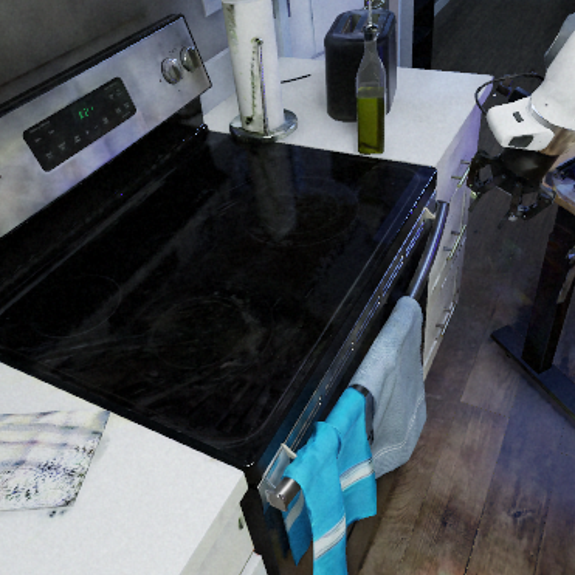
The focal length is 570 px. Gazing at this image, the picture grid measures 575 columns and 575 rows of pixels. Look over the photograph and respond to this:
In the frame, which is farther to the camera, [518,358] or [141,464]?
[518,358]

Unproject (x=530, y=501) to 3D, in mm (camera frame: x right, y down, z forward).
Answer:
(663, 582, 1561)

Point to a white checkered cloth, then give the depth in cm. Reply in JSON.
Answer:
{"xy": [56, 442], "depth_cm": 75.7}

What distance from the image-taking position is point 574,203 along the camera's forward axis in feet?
4.267

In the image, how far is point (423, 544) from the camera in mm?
1507

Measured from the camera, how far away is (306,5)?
70.17 inches

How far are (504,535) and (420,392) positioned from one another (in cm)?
68.1

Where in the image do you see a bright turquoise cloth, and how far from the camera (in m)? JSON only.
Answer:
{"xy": [333, 487], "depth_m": 0.806}

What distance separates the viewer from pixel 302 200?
1.133 m

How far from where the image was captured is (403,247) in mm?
1081

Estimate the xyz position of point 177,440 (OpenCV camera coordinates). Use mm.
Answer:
(-144, 201, 754)

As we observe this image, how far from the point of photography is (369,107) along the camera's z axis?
1164 mm

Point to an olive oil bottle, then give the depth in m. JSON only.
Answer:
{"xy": [374, 78], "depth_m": 1.123}

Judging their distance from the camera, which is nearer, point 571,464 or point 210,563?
point 210,563

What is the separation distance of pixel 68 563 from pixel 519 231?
2242 mm

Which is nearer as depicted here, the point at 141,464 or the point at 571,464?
the point at 141,464

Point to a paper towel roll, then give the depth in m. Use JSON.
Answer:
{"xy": [237, 25], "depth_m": 1.187}

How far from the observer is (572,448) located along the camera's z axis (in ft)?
5.453

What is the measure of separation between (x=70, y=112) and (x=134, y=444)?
0.597 meters

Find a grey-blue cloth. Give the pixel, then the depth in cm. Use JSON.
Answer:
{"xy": [403, 428], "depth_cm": 101.2}

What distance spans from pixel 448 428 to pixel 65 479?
4.298 ft

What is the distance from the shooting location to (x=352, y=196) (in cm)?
112.7
